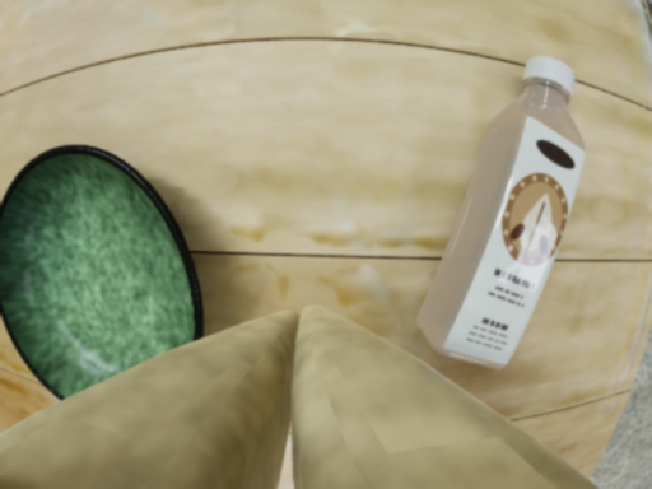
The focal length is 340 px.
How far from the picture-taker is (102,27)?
0.20 meters

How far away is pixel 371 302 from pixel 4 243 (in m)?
0.29

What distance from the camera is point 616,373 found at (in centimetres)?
24.5

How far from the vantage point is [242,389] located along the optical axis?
0.05m

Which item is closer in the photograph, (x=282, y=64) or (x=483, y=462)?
(x=483, y=462)

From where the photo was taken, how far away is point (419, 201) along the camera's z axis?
0.22 meters

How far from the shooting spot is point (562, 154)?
0.16m

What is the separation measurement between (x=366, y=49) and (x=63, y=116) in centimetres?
24.9

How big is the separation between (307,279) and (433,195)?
0.337 feet

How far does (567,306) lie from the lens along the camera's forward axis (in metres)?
0.23

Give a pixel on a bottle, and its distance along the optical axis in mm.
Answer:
(483, 307), 172 mm

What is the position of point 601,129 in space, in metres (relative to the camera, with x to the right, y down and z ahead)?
(0.235, -0.098, 0.209)

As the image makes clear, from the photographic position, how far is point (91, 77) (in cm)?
20.4

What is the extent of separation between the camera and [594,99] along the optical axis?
0.674 feet

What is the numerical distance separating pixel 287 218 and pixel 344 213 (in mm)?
38

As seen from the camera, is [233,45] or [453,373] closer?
[233,45]

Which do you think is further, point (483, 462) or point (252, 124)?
point (252, 124)

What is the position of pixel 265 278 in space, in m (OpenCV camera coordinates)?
(-0.041, 0.023, 0.228)
